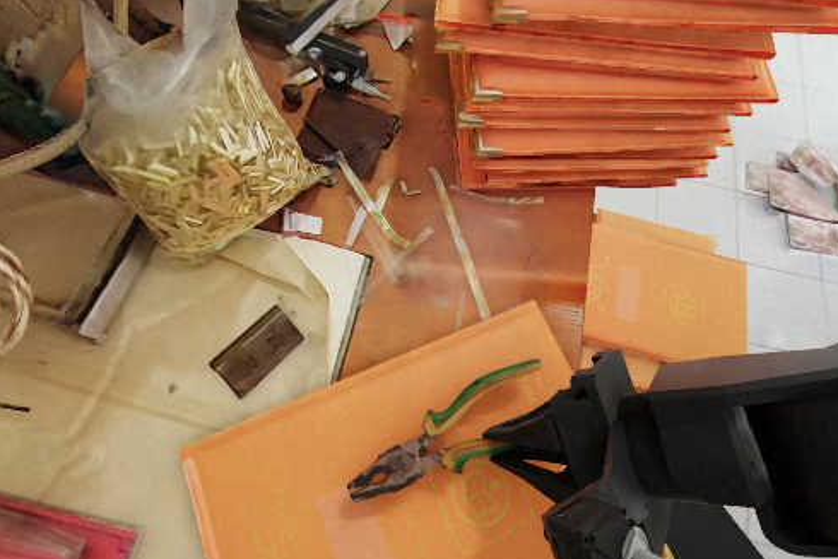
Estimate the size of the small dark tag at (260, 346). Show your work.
Physical span: about 7.9 cm
Edges: (224, 382), (289, 319)
Span in pixels = sqrt((289 - 224)^2 + (382 - 319)^2) = 91 px
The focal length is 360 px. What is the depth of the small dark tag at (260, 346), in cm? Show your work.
Depth = focal length * physical span / span in pixels = 360 * 7.9 / 91 = 31.3 cm
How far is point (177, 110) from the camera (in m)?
0.233
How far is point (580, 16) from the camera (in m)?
0.235
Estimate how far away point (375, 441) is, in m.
0.302
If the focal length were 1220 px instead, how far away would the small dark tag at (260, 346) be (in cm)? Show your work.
Depth = focal length * physical span / span in pixels = 1220 * 7.9 / 91 = 105.9 cm
